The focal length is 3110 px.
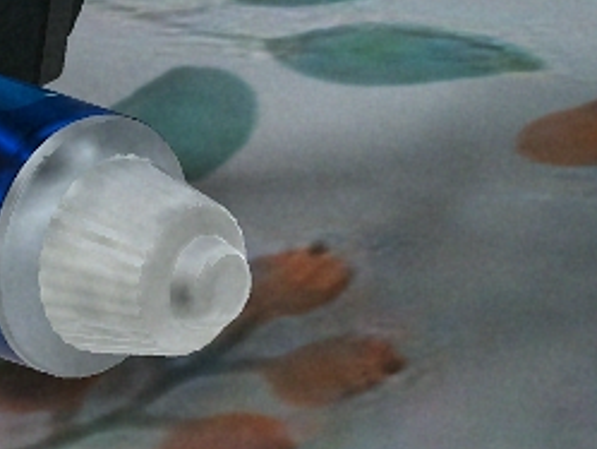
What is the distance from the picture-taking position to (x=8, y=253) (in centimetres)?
41.0

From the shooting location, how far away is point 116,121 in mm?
420

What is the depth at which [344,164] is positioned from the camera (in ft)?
1.607

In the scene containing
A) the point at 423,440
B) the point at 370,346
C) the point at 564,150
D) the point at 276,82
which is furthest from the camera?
the point at 276,82

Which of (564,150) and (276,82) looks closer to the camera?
(564,150)

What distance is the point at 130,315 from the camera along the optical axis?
1.334 feet

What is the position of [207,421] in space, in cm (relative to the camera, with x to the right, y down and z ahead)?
(-1.2, 2.7, 42.1)

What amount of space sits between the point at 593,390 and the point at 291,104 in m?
0.113

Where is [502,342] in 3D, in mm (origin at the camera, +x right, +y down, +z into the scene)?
(28, 16, 429)

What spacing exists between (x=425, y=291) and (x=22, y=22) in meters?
0.073

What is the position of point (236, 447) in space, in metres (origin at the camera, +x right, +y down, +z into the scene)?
(-0.008, 0.030, 0.413)

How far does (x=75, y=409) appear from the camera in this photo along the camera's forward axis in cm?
42.8

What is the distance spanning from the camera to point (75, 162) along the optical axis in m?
0.414

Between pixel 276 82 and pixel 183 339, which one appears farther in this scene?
pixel 276 82

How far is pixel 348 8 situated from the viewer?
548mm

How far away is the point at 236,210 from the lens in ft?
1.570

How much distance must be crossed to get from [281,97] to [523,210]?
65 mm

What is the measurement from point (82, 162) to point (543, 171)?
91mm

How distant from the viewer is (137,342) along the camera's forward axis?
1.347 feet

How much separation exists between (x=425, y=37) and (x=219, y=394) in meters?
0.123

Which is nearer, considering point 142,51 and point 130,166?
point 130,166

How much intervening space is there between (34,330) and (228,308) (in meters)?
0.027

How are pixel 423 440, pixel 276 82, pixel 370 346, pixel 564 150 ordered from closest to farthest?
pixel 423 440 → pixel 370 346 → pixel 564 150 → pixel 276 82
